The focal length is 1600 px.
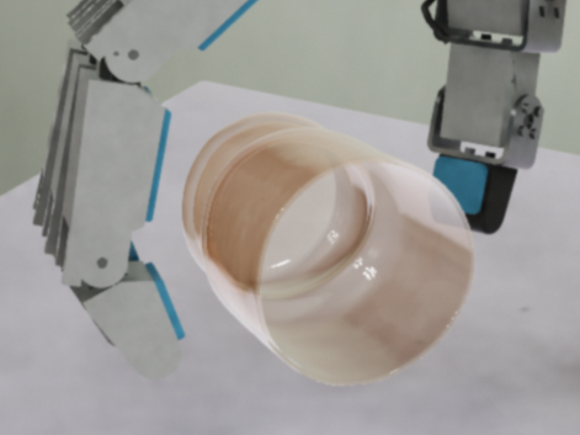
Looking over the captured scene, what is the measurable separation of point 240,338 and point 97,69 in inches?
6.26

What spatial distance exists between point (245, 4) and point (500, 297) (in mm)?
222

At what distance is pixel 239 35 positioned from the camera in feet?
4.095

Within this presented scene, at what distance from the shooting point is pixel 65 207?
447 millimetres

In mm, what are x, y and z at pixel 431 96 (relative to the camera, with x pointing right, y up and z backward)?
(107, 91, -1202)

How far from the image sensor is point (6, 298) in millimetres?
584

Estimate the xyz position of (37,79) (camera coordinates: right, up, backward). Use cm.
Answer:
(-21.1, 11.6, -134.1)

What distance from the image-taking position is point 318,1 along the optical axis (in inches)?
47.63

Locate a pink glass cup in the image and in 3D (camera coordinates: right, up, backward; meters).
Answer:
(323,201), at (0.013, 0.006, -0.608)

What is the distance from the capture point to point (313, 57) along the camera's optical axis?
1.229 metres

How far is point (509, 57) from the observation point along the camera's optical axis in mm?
556

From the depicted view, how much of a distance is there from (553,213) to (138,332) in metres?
0.299

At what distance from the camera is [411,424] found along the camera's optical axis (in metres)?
0.518

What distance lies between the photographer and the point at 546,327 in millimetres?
590
